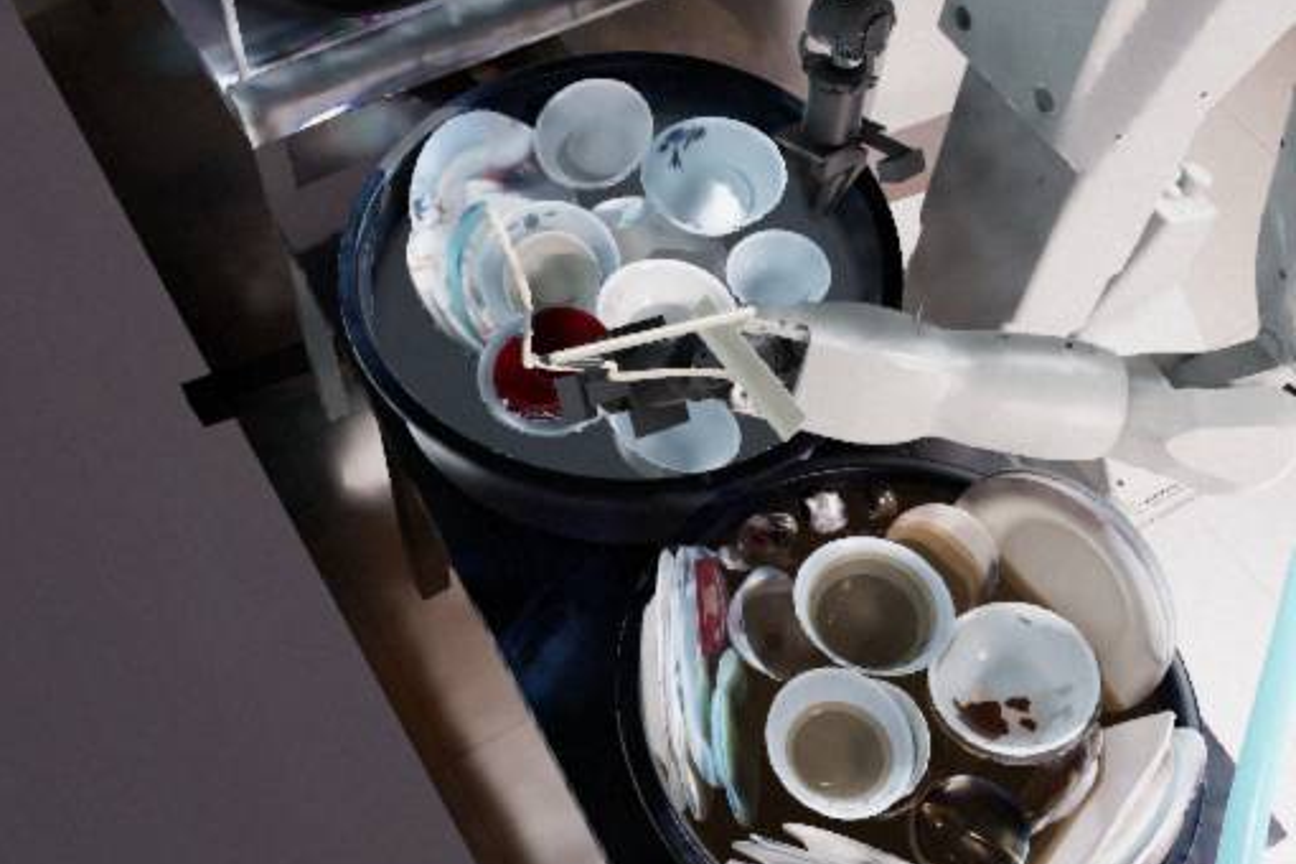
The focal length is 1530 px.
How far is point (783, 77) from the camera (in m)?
2.870
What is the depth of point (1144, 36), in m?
1.327
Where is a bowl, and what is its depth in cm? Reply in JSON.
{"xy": [900, 738], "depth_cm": 138.1}
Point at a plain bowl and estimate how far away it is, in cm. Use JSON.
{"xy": [606, 141], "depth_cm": 175.9}
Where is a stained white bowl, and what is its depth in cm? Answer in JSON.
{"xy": [1053, 682], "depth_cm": 142.8}
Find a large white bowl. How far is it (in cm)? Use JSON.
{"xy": [695, 196], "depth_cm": 172.8}
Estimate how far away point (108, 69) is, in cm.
295.8
